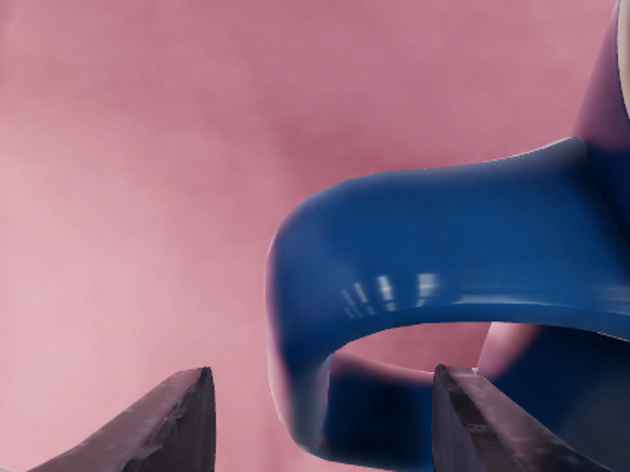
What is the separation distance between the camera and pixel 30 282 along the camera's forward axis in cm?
19.8

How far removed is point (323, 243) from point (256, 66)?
0.509 feet

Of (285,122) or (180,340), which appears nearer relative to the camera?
(180,340)

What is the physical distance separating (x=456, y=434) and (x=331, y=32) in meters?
0.17

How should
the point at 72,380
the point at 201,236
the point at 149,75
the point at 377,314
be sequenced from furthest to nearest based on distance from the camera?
the point at 149,75, the point at 201,236, the point at 72,380, the point at 377,314

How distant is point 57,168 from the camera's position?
0.21m

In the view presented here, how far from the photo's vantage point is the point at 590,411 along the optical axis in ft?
0.37

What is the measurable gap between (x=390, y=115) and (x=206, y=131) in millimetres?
47

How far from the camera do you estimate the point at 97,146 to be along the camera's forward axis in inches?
8.62

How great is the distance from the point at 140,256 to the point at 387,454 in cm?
9.6

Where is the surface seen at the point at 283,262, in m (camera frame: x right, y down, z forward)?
(-0.003, 0.003, 0.092)

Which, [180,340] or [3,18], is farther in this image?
[3,18]

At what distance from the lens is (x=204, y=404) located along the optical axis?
0.11 m

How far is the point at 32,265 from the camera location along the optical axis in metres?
0.20

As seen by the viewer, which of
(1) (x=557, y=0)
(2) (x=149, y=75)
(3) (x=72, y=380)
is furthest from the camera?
(1) (x=557, y=0)

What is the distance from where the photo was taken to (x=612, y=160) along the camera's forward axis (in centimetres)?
9.0

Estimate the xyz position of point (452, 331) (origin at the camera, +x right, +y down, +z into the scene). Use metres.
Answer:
(0.030, 0.021, 0.199)

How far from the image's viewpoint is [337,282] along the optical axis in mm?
86

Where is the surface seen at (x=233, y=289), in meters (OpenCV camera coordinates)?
(-0.018, 0.012, 0.201)

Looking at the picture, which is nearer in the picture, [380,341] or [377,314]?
[377,314]

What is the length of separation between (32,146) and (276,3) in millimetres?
78

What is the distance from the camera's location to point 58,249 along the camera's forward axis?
0.20m
